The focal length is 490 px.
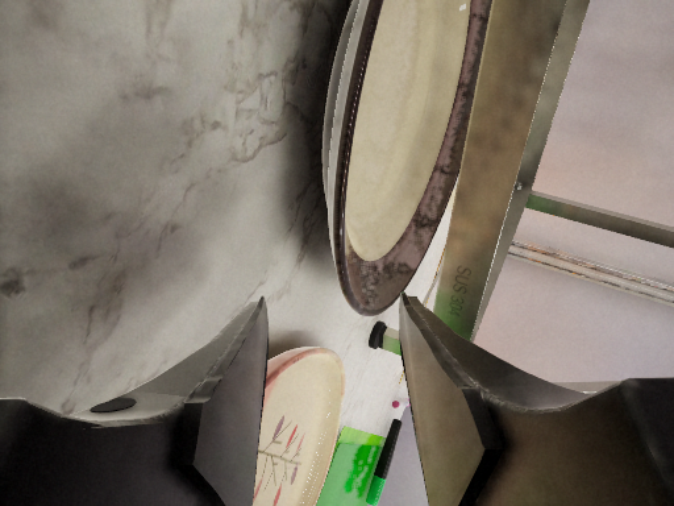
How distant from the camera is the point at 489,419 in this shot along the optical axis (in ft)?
0.25

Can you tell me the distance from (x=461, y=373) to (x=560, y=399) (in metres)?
0.02

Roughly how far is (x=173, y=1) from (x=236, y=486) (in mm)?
114

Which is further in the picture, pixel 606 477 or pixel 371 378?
pixel 371 378

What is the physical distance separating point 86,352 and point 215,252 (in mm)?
53

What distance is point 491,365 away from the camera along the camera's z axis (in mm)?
95

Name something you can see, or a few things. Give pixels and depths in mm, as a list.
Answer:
- silver metal dish rack (514, 152): 252 mm

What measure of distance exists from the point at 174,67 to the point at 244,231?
0.07 m

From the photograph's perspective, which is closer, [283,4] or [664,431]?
[664,431]

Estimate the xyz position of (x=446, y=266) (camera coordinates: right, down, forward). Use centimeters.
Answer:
(7.2, 0.9, 31.8)

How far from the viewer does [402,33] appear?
0.787 ft

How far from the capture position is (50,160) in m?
0.10

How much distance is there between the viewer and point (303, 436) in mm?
297

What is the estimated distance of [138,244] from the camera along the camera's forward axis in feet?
0.44

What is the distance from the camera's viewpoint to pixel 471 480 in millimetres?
83

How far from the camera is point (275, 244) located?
8.08 inches

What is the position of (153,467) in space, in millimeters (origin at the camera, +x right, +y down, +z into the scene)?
(-26, 30, 68)

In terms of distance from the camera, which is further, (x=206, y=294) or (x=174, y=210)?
(x=206, y=294)
